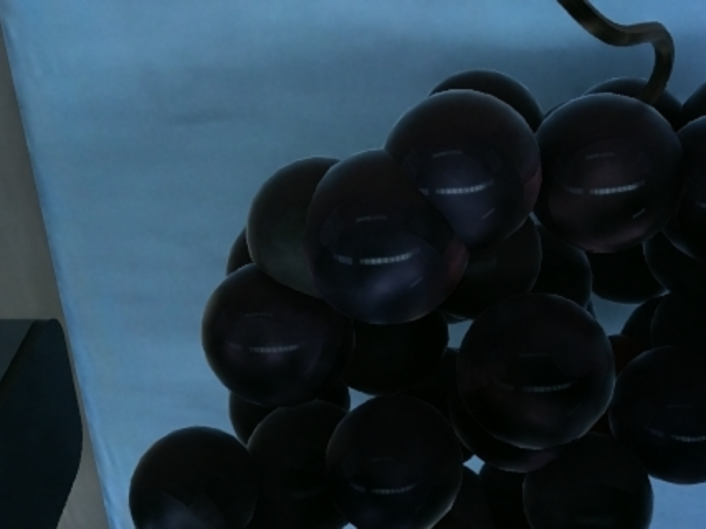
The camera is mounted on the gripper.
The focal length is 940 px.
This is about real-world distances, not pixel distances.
(1) Point (655, 328) from point (98, 328), distance?
Solution: 0.114m.
(2) What distance is point (98, 328) from the camera at?
Solution: 0.199m.
(3) Give me the range from the camera to point (655, 328).
Solution: 0.143m.
(4) Camera-to-point (455, 214) range?
Solution: 0.102m.
(5) Estimate depth: point (181, 240).
Solution: 0.184m.
(6) What's the distance from my viewpoint to point (111, 321)?
Solution: 0.197m.
(7) Point (334, 121) or point (523, 273): which one is farther away from the camera?
Solution: Point (334, 121).
(8) Any idea how far point (111, 321) is from point (523, 273)?
Solution: 0.104m.
